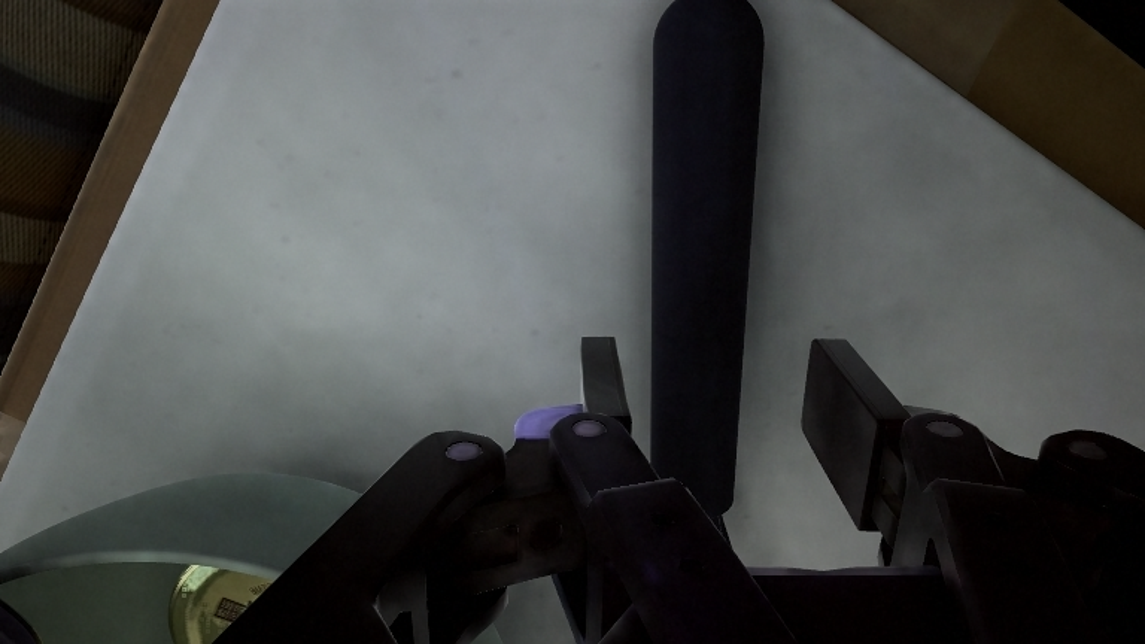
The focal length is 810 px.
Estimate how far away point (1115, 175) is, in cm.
24.0
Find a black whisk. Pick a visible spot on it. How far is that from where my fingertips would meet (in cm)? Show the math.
Where the fingertips would meet: pixel (709, 377), depth ≈ 17.0 cm
Black whisk: pixel (707, 158), depth ≈ 17.2 cm
Ahead = object depth - fingertip depth = 17.2 - 17.0 = 0.2 cm
Right of the fingertips ≈ 0.0 cm
Down from the fingertips ≈ -4.6 cm
Total distance = √(ahead² + right² + down²) = √(0.2² + 0.0² + (-4.6)²) = 4.6 cm
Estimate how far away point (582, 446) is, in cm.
11.7
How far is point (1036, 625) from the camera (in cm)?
7.9
